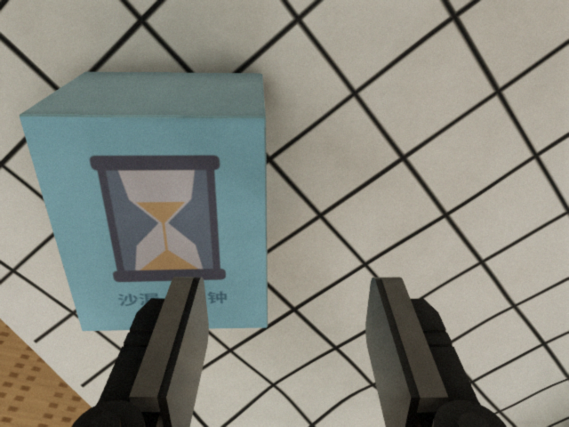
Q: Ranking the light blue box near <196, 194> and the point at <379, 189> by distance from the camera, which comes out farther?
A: point at <379, 189>
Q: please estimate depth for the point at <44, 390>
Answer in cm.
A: 64.1
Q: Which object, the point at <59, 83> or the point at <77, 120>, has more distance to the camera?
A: point at <59, 83>
